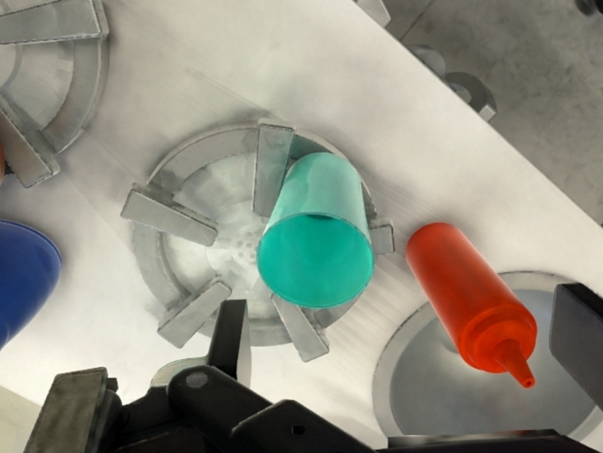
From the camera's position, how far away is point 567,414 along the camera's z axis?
1.286ft

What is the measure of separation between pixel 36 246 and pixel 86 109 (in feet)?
0.244

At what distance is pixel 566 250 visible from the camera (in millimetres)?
327

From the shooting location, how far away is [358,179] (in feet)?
0.908

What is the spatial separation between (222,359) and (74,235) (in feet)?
0.706

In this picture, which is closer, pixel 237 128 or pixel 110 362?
pixel 237 128

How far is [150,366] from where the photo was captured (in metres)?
0.347

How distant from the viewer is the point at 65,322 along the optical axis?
0.331 metres

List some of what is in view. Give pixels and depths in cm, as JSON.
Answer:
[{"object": "teal cup", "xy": [303, 249], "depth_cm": 27.5}, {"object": "red ketchup bottle", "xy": [431, 249], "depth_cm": 29.3}]

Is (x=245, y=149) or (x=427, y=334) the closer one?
(x=245, y=149)

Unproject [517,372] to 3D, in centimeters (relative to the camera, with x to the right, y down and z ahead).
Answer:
(8.6, 5.8, 22.3)

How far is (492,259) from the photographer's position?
1.072 ft

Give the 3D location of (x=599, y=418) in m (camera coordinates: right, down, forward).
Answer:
(0.201, 0.129, 0.378)

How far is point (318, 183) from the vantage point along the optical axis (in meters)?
0.246

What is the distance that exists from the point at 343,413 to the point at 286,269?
0.512 ft

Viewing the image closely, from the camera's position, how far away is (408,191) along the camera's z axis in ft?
1.007

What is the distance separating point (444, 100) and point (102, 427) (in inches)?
9.41

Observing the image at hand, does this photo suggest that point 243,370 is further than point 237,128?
No
